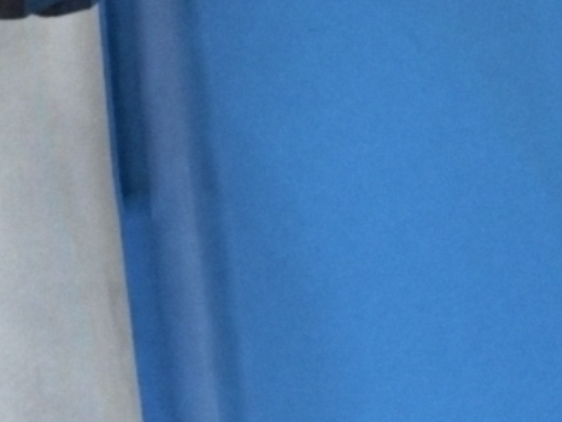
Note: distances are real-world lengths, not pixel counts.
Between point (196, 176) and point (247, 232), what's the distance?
0.027 meters.
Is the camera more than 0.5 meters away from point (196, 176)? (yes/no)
Yes.
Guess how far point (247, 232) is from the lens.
1.165 meters.
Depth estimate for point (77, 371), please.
1.237 meters.
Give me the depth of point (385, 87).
1.178 meters.
